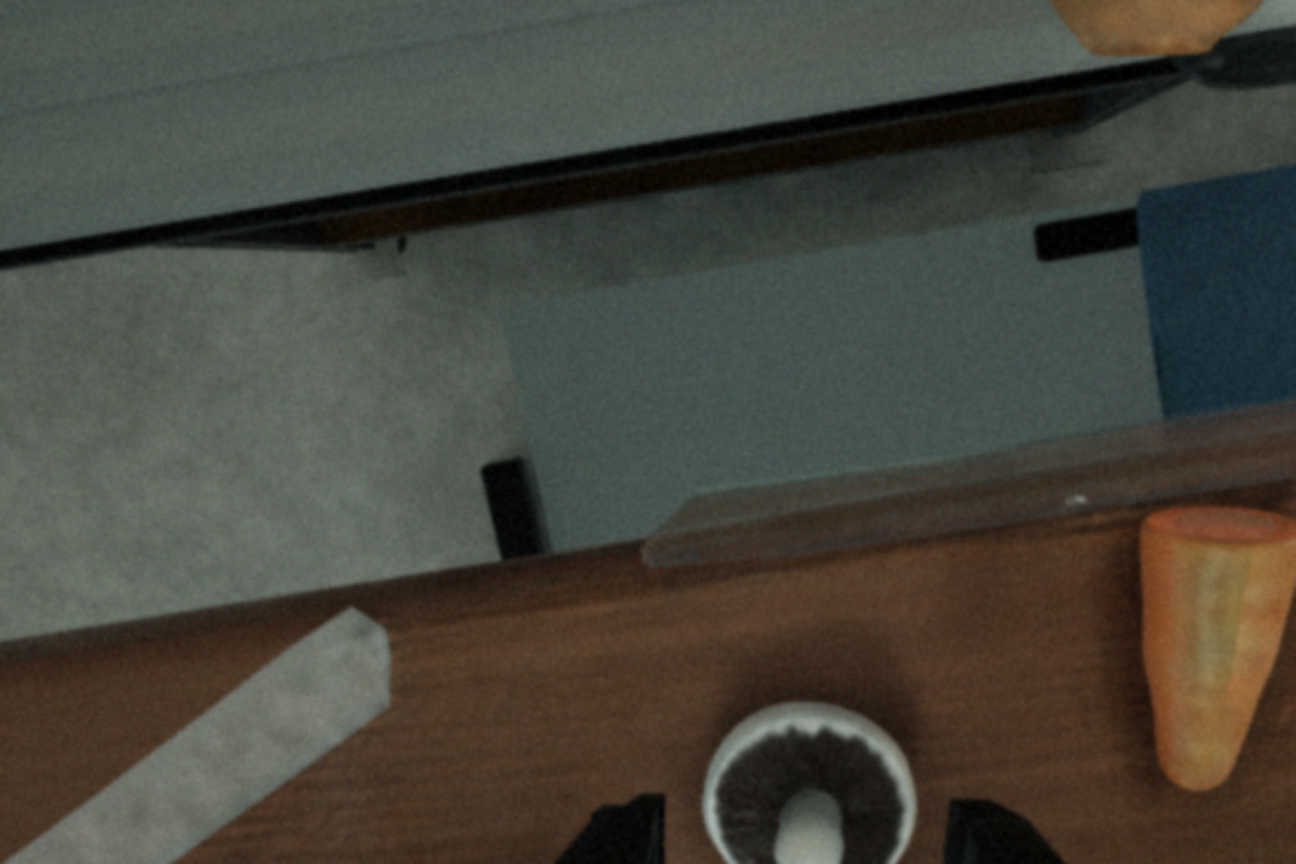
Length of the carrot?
56mm

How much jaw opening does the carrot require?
25mm

